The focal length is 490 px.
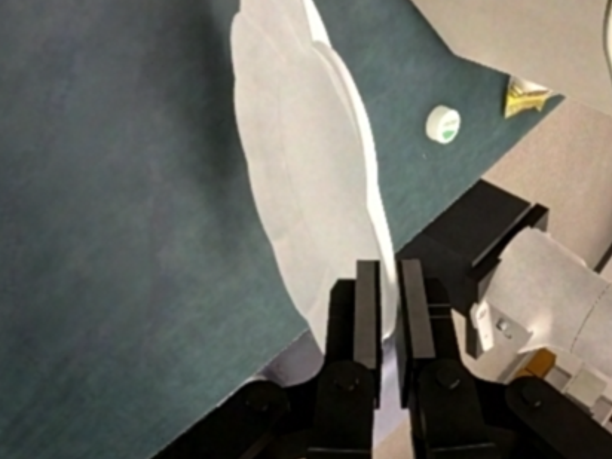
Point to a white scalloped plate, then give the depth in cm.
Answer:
[282,131], 23.6 cm

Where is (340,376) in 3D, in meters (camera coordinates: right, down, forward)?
(0.007, 0.031, 0.100)

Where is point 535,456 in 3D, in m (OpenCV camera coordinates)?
(0.053, 0.055, 0.099)

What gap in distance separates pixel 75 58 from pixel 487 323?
2.048 feet

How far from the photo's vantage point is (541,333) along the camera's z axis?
57.3cm

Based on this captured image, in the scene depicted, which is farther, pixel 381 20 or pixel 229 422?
pixel 381 20

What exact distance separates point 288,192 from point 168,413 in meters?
0.23

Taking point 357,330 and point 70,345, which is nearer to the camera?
point 357,330

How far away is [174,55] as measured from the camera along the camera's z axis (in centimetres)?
24.8

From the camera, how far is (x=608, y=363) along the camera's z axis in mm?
498

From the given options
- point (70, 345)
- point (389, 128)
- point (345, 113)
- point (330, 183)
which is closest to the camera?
point (345, 113)

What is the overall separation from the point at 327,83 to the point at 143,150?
141 millimetres

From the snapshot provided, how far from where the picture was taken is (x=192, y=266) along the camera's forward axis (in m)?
0.32

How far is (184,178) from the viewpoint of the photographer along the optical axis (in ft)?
0.95

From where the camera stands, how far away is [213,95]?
275mm

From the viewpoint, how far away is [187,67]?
257 mm

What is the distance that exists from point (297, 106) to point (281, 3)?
0.05 m

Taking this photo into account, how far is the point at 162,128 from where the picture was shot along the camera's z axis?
0.871ft
